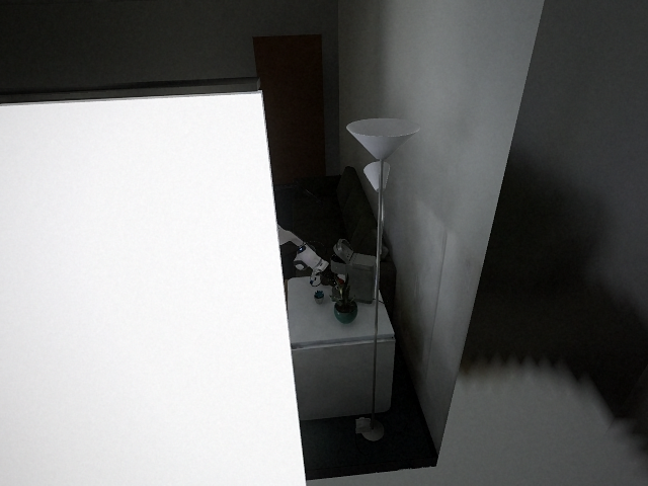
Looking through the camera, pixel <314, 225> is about 12.1 feet away.
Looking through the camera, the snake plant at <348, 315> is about 6.8 feet away.
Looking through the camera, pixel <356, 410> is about 7.6 feet away.
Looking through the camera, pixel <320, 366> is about 6.9 feet away.
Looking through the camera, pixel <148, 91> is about 2.9 feet away.
